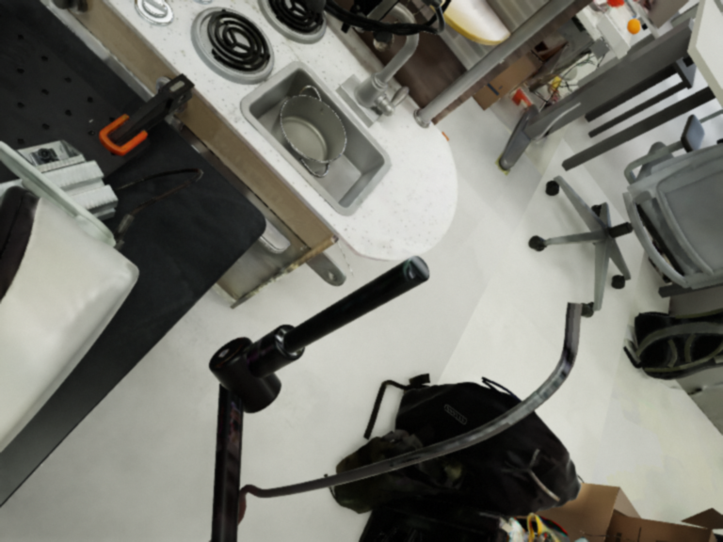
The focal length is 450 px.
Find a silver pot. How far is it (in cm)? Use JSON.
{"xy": [320, 134], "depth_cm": 85.7}
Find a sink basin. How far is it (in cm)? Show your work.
Location: (261, 111)
Opposite edges: (266, 81), (370, 191)
Apparent size = √((370 - 266)² + (191 - 81)²) = 151 px
True size ≈ 25.3 cm
Depth = focal length · true size / apparent size = 450 · 25.3 / 151 = 75.4 cm
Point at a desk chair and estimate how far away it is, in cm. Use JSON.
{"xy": [669, 197], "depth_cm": 161.6}
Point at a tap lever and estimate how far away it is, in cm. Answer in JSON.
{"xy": [383, 106], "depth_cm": 81.6}
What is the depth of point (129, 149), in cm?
43.3
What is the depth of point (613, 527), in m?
1.337
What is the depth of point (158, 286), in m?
0.433
